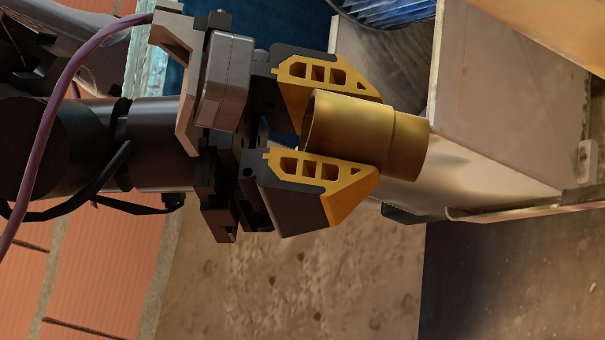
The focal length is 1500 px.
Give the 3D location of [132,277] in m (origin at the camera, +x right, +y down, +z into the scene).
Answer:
(-0.280, 0.177, 2.468)

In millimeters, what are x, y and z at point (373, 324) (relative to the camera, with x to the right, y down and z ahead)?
(101, 222, 2148)

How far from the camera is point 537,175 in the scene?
1.03 metres

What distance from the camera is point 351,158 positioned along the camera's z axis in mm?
836

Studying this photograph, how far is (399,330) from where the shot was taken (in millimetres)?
2108

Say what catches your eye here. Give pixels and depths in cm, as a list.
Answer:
- pipe fitting [360,123]: 83.3 cm

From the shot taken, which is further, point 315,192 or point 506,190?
point 506,190

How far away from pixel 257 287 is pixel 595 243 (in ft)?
4.38

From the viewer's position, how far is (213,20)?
0.80 m

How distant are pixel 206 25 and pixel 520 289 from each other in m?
0.39

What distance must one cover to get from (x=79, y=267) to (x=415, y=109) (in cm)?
137.8

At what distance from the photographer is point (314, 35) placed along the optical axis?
1143 millimetres

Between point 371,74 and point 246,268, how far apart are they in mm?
1332

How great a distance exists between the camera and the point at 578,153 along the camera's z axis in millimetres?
1064

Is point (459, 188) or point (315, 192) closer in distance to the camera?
point (315, 192)

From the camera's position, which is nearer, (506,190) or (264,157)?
(264,157)

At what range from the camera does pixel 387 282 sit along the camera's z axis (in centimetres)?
215.3

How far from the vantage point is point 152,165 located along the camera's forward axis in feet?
2.81
